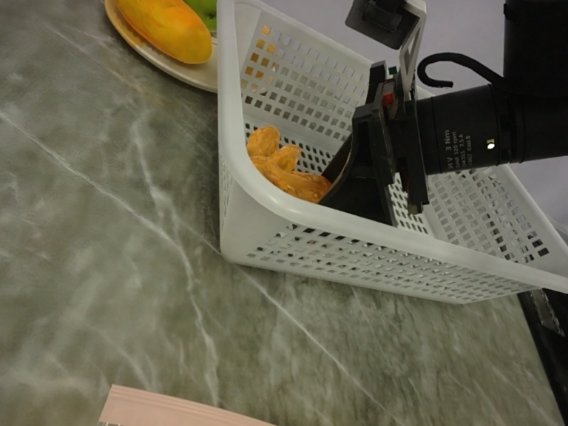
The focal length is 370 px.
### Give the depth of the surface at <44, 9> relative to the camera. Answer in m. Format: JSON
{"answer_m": 0.359}

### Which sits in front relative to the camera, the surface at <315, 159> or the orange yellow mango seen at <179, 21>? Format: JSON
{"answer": "orange yellow mango seen at <179, 21>"}

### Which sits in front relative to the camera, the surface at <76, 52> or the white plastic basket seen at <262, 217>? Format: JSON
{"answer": "white plastic basket seen at <262, 217>"}

